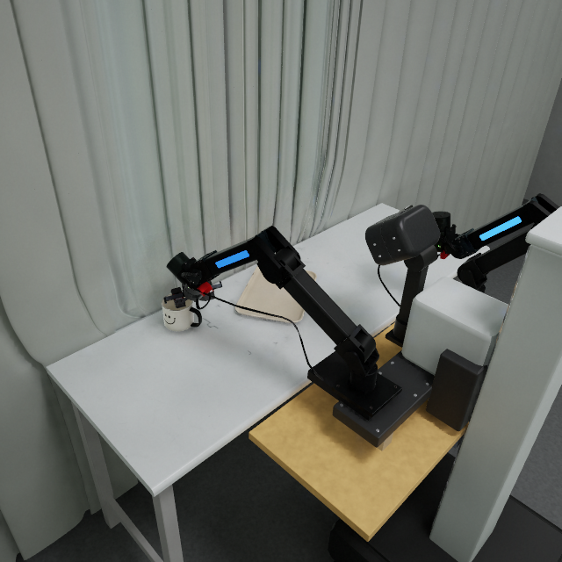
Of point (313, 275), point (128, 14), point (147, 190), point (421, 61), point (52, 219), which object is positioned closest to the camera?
point (128, 14)

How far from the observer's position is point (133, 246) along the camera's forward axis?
4.869ft

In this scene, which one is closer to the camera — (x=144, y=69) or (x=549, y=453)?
(x=144, y=69)

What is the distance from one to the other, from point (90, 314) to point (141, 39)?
2.445 feet

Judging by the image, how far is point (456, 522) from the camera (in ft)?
4.821

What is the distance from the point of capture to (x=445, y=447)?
4.231ft

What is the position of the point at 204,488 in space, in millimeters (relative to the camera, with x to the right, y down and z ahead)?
(-294, 795, 1993)

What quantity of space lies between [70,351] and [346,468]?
2.729 ft

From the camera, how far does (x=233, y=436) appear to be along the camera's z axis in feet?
4.195

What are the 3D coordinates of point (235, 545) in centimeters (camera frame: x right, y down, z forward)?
(-15.8, 92.2, 181.4)

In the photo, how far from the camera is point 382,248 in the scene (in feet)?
4.246

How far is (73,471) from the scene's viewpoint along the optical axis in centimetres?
173.7

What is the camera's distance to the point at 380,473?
4.008 ft

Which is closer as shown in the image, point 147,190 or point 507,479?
point 507,479

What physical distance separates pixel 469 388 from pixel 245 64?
3.501ft

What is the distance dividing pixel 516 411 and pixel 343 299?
69.6cm

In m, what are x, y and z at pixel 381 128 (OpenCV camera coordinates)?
(0.409, -0.620, 2.119)

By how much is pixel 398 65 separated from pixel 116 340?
1463 millimetres

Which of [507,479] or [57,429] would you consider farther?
[57,429]

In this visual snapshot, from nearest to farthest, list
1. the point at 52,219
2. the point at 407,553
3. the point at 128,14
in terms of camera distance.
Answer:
1. the point at 128,14
2. the point at 52,219
3. the point at 407,553

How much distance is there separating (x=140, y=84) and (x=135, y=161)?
0.631ft

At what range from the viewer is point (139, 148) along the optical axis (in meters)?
1.365

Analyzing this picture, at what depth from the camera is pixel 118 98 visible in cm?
126.6
